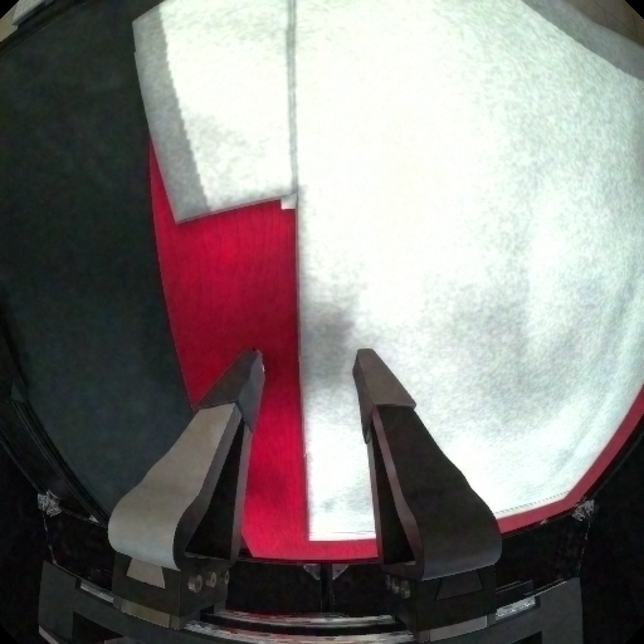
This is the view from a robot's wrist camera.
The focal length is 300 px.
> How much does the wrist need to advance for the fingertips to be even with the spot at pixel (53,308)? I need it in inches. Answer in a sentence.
In the pointing direction, the distance still to close between the jaws and the spot at pixel (53,308) is 3.4 inches.
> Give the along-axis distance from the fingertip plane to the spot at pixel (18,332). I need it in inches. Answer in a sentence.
Measured along the approach axis, the fingertips are short of the spot at pixel (18,332) by 3.0 inches.
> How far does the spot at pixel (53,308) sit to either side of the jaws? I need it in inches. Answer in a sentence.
Seen from the wrist camera, the spot at pixel (53,308) is offset from the fingertips by 9.9 inches to the left.
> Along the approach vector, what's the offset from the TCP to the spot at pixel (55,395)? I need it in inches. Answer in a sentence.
The fingertips would draw level with the spot at pixel (55,395) after a forward move of 1.9 inches.
